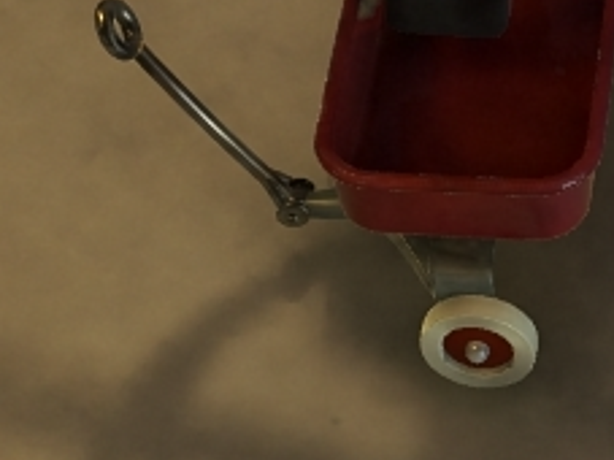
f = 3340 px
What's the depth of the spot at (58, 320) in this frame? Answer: About 606 mm.
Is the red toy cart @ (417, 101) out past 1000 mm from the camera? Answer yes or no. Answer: No.
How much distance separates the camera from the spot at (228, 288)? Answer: It's 609 mm away.
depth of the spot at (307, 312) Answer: The spot at (307, 312) sits about 604 mm away.
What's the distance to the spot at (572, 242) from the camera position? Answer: About 611 mm.
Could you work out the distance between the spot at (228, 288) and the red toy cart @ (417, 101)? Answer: My estimate is 48 mm.
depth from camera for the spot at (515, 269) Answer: 608 mm from the camera.
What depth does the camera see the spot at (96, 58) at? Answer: Estimated at 649 mm.
